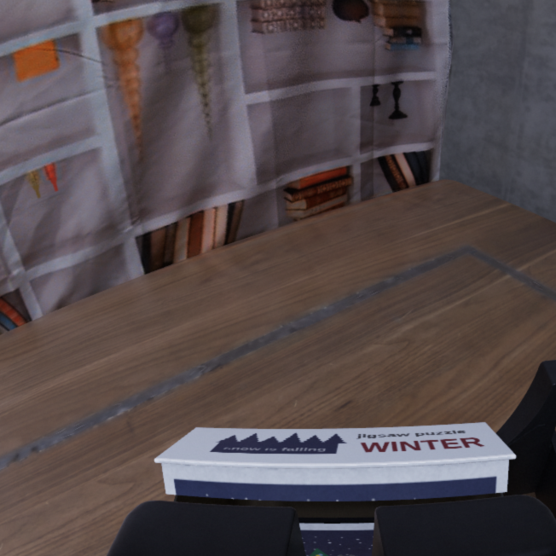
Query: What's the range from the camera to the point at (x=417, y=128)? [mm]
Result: Roughly 876 mm
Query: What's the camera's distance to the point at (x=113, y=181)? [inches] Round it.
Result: Roughly 24 in
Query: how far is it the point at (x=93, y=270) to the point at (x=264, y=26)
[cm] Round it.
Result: Roughly 45 cm
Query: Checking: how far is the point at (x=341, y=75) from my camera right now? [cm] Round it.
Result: Roughly 74 cm
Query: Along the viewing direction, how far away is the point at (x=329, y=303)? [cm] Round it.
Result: Roughly 58 cm
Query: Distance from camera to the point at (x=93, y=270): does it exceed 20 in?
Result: Yes
